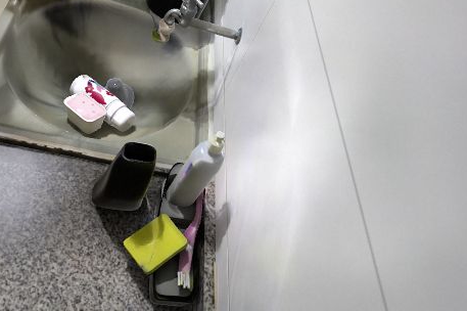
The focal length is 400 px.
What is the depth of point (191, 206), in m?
0.770
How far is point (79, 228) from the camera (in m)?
0.736
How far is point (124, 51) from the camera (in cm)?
119.5
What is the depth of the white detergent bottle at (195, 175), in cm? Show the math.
Real size ~ 5.5 cm
Edges: (182, 166), (208, 184)
Size in the image = sqrt((208 - 182)**2 + (184 - 166)**2) = 32 px
Depth = focal length * real size / size in the image = 400 * 5.5 / 32 = 68.8 cm
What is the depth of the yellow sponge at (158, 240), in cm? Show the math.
Real size ~ 9.1 cm
Edges: (133, 260), (176, 228)
Size in the image = sqrt((176 - 133)**2 + (260 - 228)**2) = 54 px
Depth = focal length * real size / size in the image = 400 * 9.1 / 54 = 67.4 cm
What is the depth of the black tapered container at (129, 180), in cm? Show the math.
Real size ~ 7.6 cm
Edges: (107, 168), (148, 185)
Size in the image = sqrt((148 - 107)**2 + (185 - 168)**2) = 44 px
Depth = focal length * real size / size in the image = 400 * 7.6 / 44 = 69.1 cm
